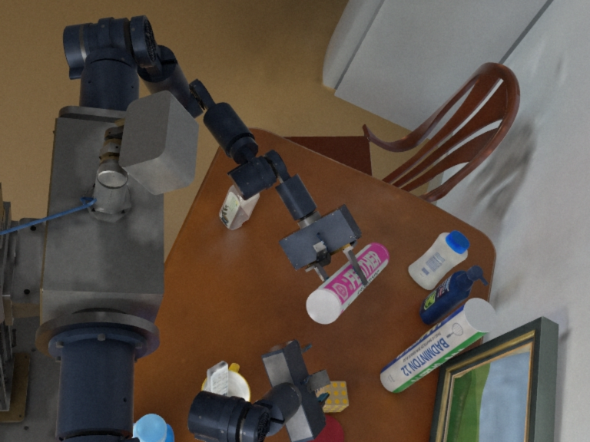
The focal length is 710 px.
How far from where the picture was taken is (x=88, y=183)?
1.048 metres

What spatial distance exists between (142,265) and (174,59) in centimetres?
55.2

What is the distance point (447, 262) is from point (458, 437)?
408 mm

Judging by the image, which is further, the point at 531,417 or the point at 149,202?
the point at 531,417

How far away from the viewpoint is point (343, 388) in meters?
1.553

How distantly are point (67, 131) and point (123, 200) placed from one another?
0.155 metres

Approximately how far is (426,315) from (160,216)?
35.26 inches

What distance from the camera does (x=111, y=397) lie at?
954 mm

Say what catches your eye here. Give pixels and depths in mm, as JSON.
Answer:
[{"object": "white bottle", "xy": [435, 265], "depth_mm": 1734}, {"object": "blue pump bottle", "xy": [459, 291], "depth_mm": 1627}]

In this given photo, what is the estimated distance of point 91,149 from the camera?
1078 millimetres

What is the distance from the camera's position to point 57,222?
100.2 cm

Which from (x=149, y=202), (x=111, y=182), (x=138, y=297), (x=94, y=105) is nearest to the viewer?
(x=111, y=182)

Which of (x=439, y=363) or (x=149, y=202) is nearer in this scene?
(x=149, y=202)

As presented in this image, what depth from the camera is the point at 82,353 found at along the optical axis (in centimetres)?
97.4

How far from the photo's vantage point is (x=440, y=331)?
4.608ft

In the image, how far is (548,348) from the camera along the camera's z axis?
140.1 centimetres

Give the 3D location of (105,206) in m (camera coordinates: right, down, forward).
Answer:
(-0.271, -0.020, 1.014)

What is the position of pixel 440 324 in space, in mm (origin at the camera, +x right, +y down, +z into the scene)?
(291, 208, 1414)
